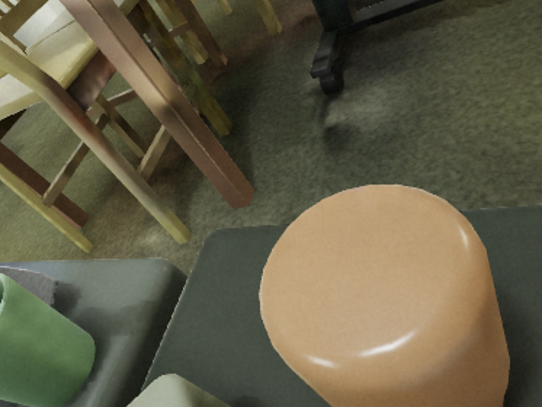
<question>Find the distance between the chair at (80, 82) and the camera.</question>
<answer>31.7 inches.</answer>
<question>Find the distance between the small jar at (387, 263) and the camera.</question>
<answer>3.9 inches.</answer>
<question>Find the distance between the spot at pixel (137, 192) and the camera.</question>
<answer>35.3 inches.</answer>
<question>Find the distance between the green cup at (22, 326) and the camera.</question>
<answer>7.9 inches.</answer>
